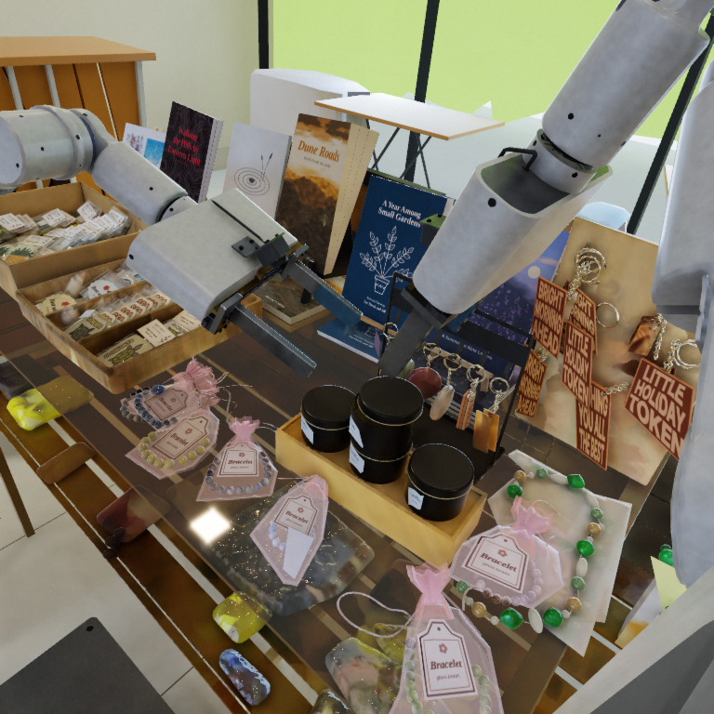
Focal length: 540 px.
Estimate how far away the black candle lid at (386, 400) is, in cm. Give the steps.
Real size ≈ 6.5 cm
Opposite edges: (358, 398), (422, 404)
Size in pixels = sqrt((422 - 358)^2 + (404 - 398)^2) = 64 px
Depth = focal length * real size / size in pixels = 540 * 6.5 / 64 = 54.8 cm
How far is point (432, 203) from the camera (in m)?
0.76
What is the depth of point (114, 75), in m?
1.93
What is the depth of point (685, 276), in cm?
20.5
